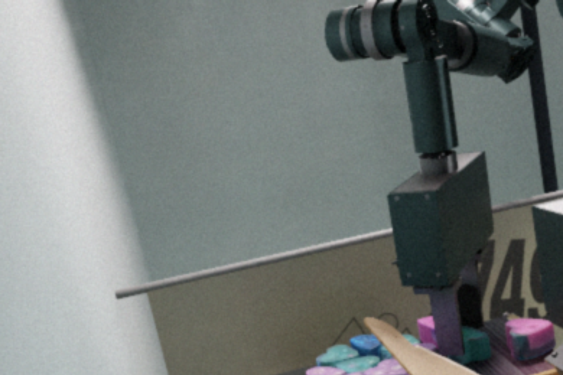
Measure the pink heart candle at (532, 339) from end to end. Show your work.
Physical span ≈ 4.8 cm
Edges: (507, 339), (555, 339)
Apparent span = 555 - 507 = 48 px
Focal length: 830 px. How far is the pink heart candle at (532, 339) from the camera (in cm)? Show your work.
Depth = focal length · physical span / apparent span = 830 · 4.8 / 48 = 83.0 cm
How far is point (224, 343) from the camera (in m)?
0.930
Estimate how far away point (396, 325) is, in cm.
97.5
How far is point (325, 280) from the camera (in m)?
0.939
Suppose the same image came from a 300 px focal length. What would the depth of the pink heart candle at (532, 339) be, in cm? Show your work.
Depth = focal length · physical span / apparent span = 300 · 4.8 / 48 = 30.0 cm
